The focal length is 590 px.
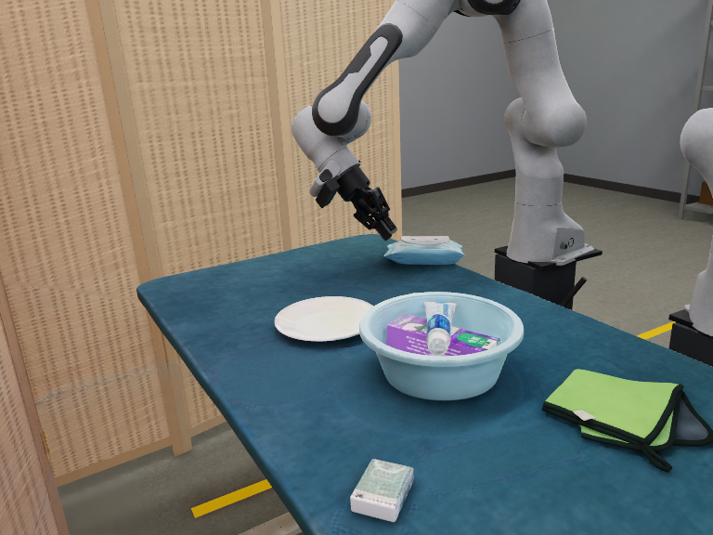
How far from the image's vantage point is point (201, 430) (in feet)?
6.662

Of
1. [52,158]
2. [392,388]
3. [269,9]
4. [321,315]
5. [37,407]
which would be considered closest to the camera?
[392,388]

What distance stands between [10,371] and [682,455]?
118.1cm

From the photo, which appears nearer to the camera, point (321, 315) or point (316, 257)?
point (321, 315)

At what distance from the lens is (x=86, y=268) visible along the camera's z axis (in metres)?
1.677

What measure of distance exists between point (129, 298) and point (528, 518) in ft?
4.681

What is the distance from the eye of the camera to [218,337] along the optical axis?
1.128m

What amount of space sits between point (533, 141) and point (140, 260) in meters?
1.157

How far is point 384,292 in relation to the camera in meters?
1.307

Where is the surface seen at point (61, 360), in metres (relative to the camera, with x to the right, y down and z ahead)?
(-0.859, 0.272, 1.708)

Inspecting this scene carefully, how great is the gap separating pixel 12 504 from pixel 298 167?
1288 millimetres

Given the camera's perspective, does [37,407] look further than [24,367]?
Yes

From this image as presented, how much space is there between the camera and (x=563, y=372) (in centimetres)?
94.6

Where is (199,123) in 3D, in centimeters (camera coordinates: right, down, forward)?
(-47.6, -43.3, 177.1)

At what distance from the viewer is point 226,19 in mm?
1752

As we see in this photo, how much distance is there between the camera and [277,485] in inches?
29.05

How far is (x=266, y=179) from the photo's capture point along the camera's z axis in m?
1.970
